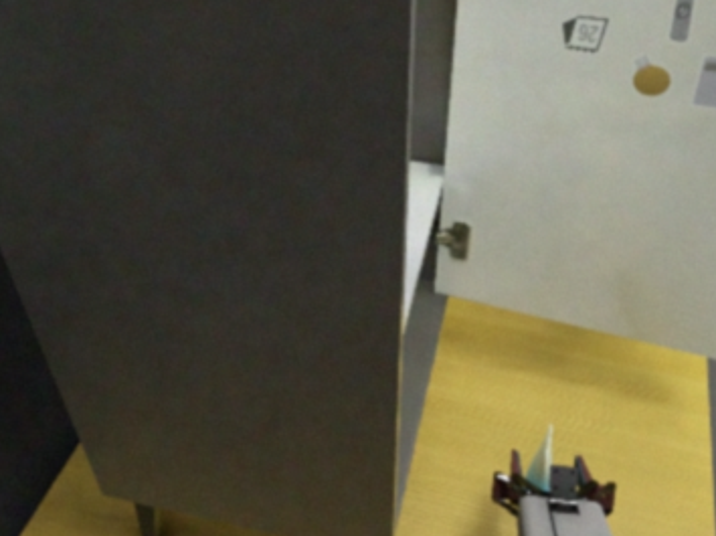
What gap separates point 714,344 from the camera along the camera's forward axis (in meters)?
0.963

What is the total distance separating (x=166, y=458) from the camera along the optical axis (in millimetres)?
797

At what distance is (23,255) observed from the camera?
629 mm

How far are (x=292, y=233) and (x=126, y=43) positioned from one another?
16.0 cm

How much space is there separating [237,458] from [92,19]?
1.460 ft

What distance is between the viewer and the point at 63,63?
0.485 meters

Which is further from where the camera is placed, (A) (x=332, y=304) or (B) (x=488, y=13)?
(B) (x=488, y=13)

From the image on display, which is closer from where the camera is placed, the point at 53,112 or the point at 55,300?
the point at 53,112

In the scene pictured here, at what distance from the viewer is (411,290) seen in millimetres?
799

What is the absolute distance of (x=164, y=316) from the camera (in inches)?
25.13

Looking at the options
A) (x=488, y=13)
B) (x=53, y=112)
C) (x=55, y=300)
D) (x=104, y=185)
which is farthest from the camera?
(x=488, y=13)

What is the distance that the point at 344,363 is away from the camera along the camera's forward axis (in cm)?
62.3

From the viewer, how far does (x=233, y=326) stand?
626 mm

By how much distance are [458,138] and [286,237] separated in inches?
15.54

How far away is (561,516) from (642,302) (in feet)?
0.979

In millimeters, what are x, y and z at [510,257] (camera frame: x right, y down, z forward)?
(188, -13, 977)

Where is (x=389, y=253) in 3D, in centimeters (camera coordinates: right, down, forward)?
(2.1, -1.0, 53.0)

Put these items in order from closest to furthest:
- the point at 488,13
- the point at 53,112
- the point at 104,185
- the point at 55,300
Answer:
the point at 53,112
the point at 104,185
the point at 55,300
the point at 488,13

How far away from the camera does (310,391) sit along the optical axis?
0.661 m

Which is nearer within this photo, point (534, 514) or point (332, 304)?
point (332, 304)

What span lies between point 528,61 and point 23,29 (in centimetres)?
49.1

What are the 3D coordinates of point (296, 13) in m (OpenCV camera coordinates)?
(-0.033, -0.137, 0.420)

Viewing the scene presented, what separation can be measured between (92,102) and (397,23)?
0.688 ft
